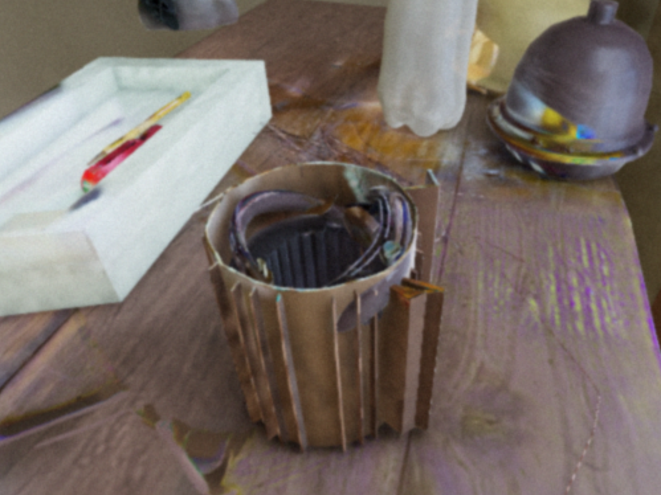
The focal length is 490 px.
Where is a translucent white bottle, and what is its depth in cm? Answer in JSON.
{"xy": [423, 101], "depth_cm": 58.7}
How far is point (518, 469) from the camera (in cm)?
30.3
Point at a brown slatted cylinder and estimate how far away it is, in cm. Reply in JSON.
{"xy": [334, 226], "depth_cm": 31.4}
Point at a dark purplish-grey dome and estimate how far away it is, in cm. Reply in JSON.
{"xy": [588, 118], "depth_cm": 51.4}
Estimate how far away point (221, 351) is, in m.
0.363
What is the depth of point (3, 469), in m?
0.292
